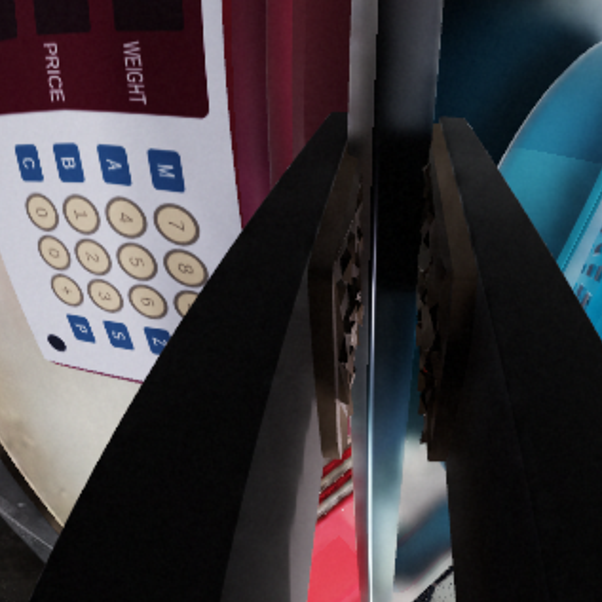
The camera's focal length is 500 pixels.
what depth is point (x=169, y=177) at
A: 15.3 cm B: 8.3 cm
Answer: A
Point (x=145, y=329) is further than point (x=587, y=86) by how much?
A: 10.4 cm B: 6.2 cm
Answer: A
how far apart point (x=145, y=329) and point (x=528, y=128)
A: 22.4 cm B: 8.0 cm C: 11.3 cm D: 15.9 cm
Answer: D
